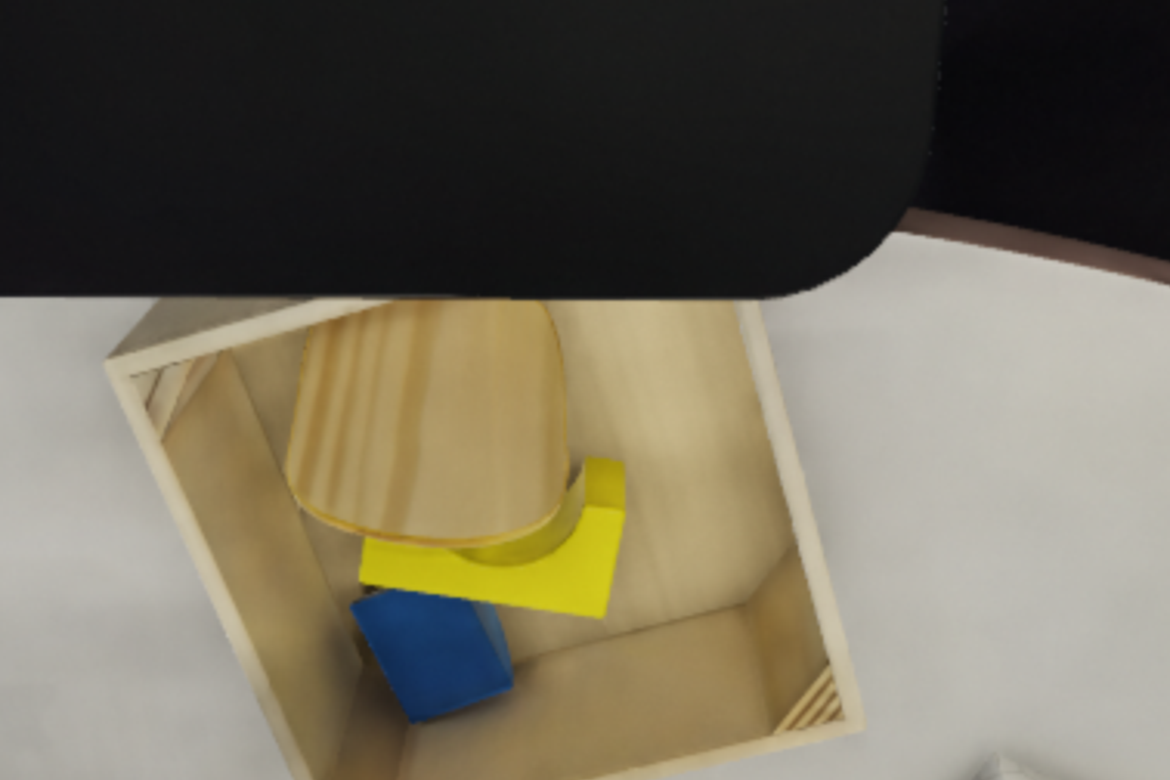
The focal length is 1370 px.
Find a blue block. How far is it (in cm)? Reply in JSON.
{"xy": [447, 657], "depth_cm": 35.3}
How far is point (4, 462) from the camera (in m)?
0.354
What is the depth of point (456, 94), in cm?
16.8
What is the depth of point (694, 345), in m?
0.337
